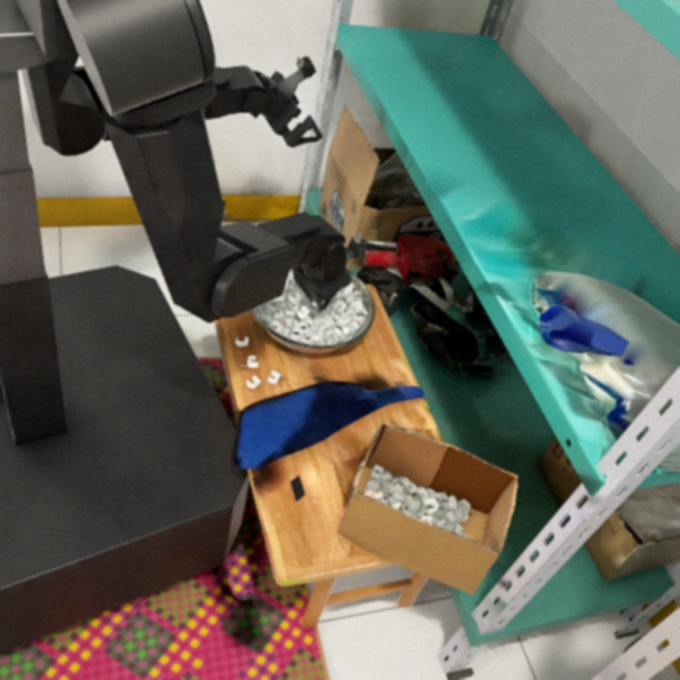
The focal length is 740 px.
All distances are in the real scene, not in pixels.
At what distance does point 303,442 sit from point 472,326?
2.057 feet

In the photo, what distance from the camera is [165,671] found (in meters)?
1.25

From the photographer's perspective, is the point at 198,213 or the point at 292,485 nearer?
the point at 198,213

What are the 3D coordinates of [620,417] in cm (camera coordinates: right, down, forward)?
(35.2, 9.7, 93.0)

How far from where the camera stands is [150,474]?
1.21 meters

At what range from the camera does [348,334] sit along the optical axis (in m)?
1.39

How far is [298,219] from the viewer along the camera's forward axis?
3.819 feet

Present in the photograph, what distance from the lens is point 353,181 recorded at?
65.37 inches

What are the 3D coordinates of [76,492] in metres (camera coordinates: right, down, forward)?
(-0.414, 0.239, 1.167)

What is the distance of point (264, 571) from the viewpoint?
140.2 centimetres

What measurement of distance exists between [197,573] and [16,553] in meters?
0.34

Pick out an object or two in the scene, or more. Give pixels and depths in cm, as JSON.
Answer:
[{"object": "blue cloth", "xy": [314, 419], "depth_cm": 127.6}, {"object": "bowl", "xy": [368, 299], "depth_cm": 144.6}, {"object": "open cardboard box", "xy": [492, 508], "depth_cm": 120.1}]

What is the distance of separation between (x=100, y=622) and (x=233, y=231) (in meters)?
0.74

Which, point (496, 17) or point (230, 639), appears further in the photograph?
point (496, 17)

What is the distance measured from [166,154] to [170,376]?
682mm

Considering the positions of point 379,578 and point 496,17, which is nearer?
point 379,578

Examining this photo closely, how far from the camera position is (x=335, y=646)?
1337 millimetres

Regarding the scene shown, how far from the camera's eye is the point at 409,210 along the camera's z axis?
5.466 ft
